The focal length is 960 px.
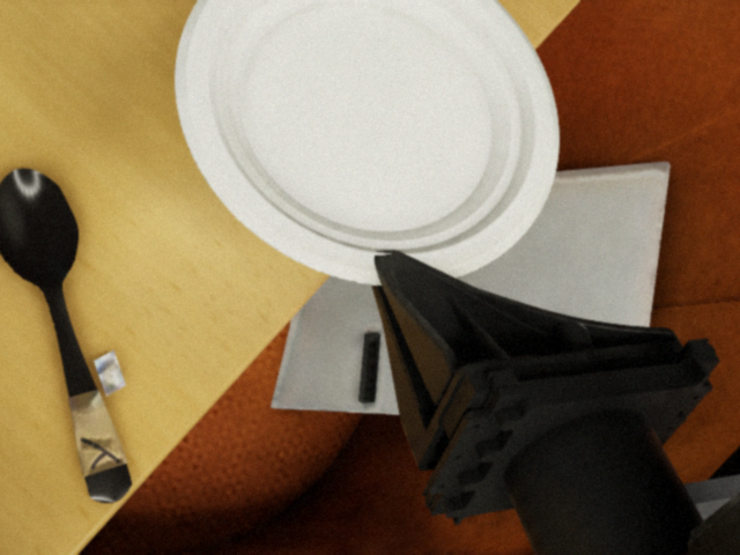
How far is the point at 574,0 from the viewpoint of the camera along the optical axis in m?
0.621

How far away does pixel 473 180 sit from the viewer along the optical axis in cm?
43.3

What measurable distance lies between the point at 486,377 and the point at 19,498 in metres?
0.226

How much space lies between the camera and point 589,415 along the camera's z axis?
33.0 centimetres

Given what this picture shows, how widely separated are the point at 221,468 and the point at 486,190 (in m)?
0.398

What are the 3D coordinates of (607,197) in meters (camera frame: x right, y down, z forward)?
(0.171, -0.058, 0.691)

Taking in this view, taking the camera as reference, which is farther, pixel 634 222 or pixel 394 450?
pixel 394 450

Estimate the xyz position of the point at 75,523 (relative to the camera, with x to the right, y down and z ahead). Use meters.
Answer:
(-0.131, 0.109, 0.426)

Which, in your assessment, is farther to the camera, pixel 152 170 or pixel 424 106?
pixel 152 170

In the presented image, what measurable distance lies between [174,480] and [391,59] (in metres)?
0.410

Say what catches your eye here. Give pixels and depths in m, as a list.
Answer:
- black spoon [28,222]: 0.457 m

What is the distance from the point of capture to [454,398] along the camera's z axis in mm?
332

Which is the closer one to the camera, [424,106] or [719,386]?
[424,106]

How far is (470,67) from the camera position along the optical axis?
454 millimetres

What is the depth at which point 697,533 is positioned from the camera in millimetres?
279

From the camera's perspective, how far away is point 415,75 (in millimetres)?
443

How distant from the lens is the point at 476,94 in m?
0.450

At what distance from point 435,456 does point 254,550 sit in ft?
1.304
